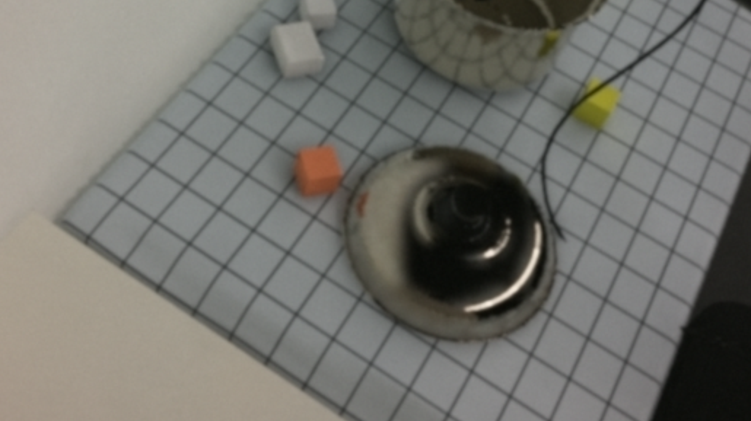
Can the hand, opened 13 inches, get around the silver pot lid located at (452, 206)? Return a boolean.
True

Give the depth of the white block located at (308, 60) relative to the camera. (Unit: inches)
40.1 inches.

